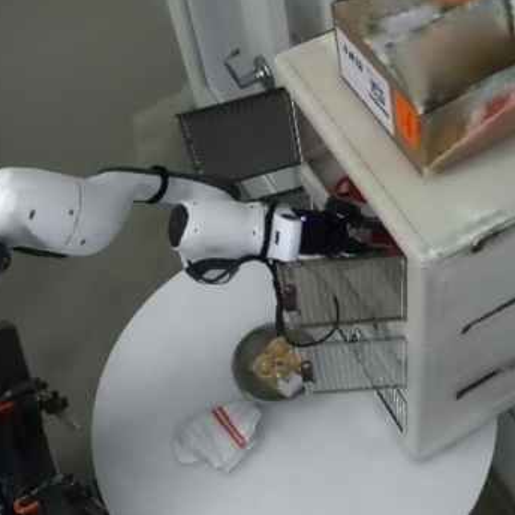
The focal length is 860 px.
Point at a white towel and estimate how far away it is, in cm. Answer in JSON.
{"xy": [238, 433], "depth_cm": 187.0}
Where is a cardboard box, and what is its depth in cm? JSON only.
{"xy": [436, 27], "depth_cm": 116.4}
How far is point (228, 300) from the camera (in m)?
2.11
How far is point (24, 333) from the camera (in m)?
2.90
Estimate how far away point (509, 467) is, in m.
2.38
